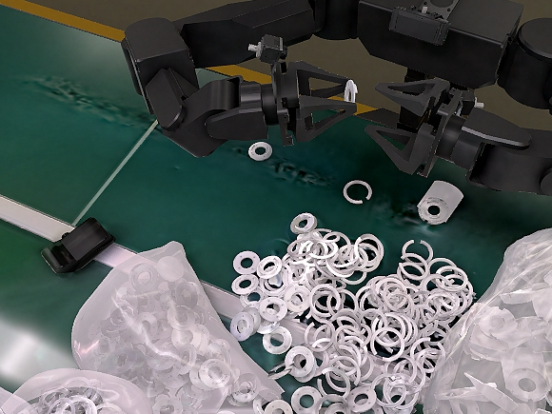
The spot at (529, 219) is how far from the camera? Report lengths in cm. -> 104.9 cm
What's the length of the vector from the spot at (368, 391) to the disc at (270, 300)? Report lengths in cm. -> 20.8 cm
distance camera the disc at (270, 300)
Report lengths in cm. -> 97.4 cm
Length of the straight line joining the black box at (77, 249) and the spot at (104, 220)? Report lengths in cm. -> 8.3 cm
When you look at this picture and think about how far things are from the camera, which would you say is nearer, the spot at (368, 391) or the spot at (454, 178)? -> The spot at (368, 391)
How far off is the black box at (77, 249) from whoever took this picture? Report lengths in cm. -> 105.8 cm
